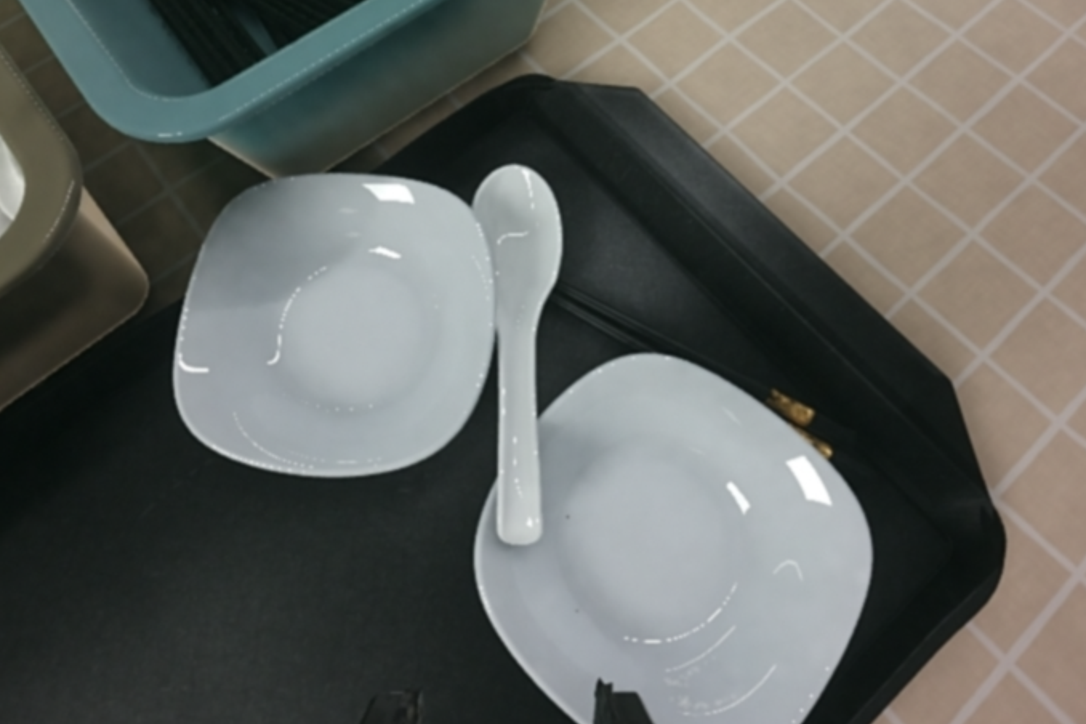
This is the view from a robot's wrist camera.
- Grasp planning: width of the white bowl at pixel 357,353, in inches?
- about 4.9 in
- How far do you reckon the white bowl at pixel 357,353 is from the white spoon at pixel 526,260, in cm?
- about 8.6 cm
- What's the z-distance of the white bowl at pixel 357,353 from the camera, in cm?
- about 22.1 cm
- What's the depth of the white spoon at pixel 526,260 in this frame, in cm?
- about 22.8 cm
